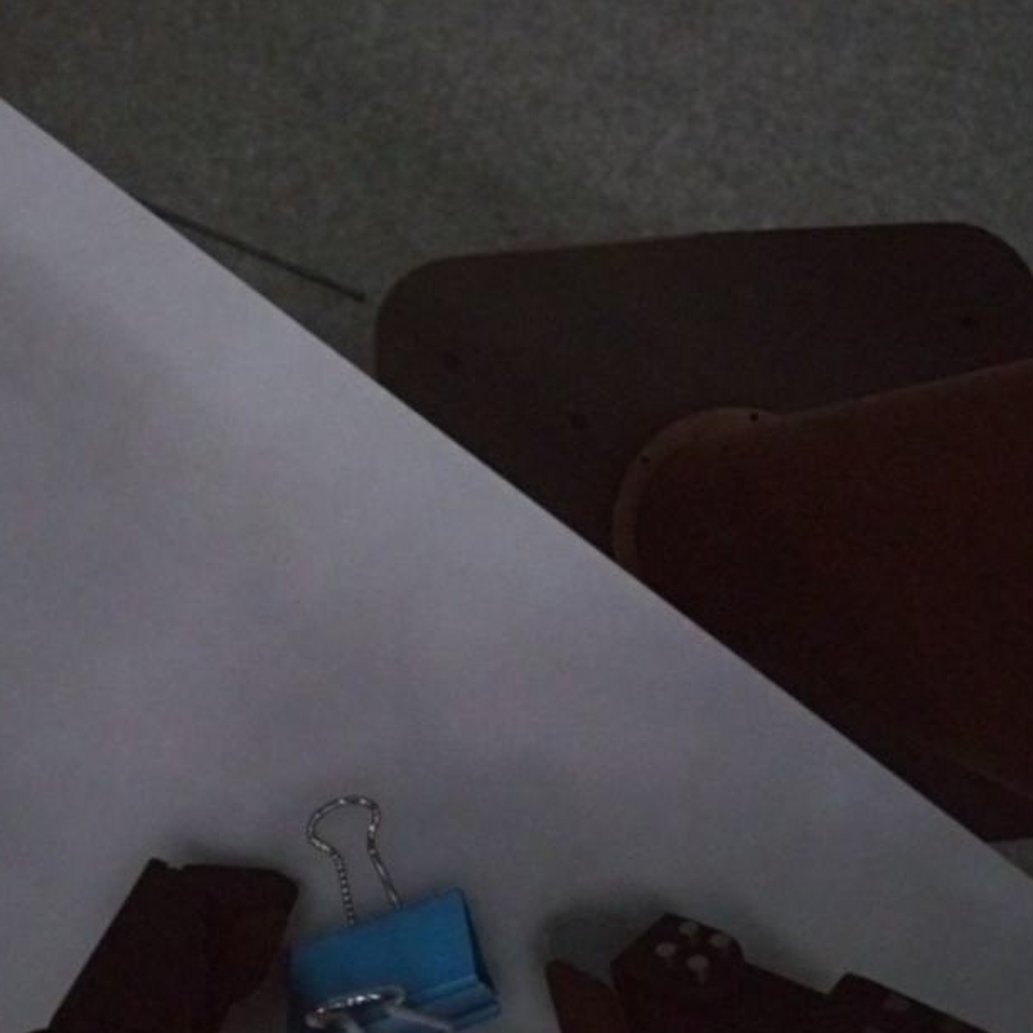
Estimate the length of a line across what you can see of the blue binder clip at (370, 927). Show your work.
Real size ≈ 4.2 cm
Edge pixels: (291, 954), (464, 896)
Size in pixels = √((464 - 291)² + (954 - 896)²) = 182 px
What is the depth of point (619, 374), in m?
0.54
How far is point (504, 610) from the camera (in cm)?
17.1
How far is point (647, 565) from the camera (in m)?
0.49
